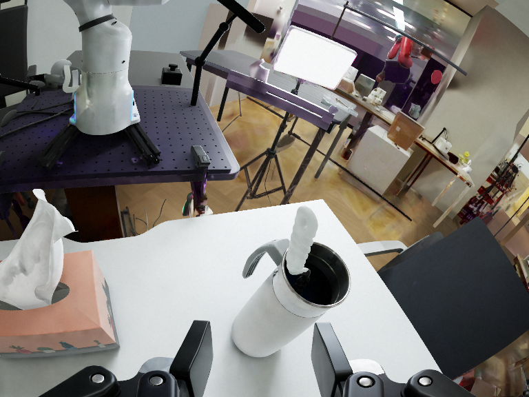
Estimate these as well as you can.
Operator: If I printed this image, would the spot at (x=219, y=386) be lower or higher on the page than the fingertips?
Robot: lower
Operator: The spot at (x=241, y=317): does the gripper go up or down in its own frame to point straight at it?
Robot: down
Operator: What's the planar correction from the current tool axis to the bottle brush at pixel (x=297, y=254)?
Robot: 2.8 cm right, then 1.3 cm up
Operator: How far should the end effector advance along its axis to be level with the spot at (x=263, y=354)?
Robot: about 23.3 cm
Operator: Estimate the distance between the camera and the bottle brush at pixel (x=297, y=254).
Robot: about 19.5 cm
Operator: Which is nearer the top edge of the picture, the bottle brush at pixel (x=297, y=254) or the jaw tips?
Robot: the bottle brush at pixel (x=297, y=254)
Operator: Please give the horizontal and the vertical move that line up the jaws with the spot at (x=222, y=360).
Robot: 6.9 cm left, then 21.6 cm down
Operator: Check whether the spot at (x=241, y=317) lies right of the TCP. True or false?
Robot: false
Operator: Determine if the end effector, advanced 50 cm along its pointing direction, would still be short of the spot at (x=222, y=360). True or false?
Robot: false
